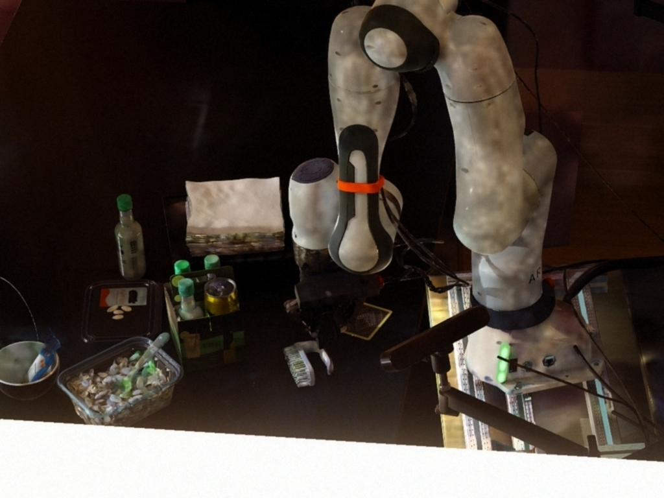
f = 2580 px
### What's the depth to the scrub brush at (303, 365)?
Roughly 429 cm.

### i need the depth for the yellow can at (223, 303)
Looks like 427 cm.

### does the camera sit more than 330 cm from the bottle carrier box at (208, 348)
yes

### How far away from the viewer does the blue snack packet at (52, 343) sit?
The blue snack packet at (52, 343) sits about 432 cm away.

### depth from camera for the surface at (409, 44)
376 cm.

### What's the distance from my viewpoint to the surface at (121, 300)?
451 cm.

